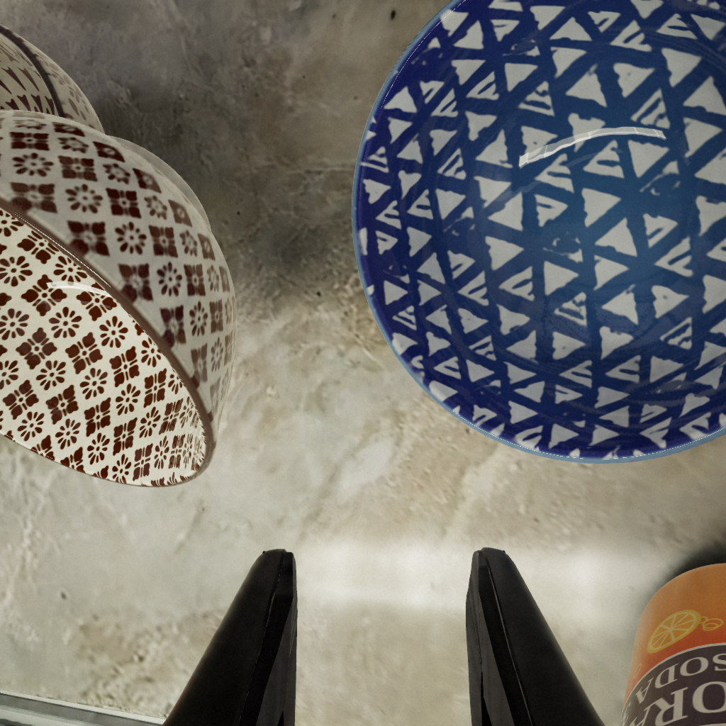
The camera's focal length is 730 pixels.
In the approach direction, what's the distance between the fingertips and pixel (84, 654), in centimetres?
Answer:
Approximately 13.8 cm
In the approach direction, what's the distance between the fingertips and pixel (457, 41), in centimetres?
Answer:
Approximately 12.6 cm
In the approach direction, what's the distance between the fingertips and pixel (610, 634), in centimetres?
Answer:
Approximately 8.3 cm
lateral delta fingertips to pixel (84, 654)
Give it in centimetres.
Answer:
14.4 cm to the left
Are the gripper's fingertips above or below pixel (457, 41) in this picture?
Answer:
Below
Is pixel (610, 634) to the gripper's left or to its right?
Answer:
Right
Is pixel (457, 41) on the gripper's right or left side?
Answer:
Right
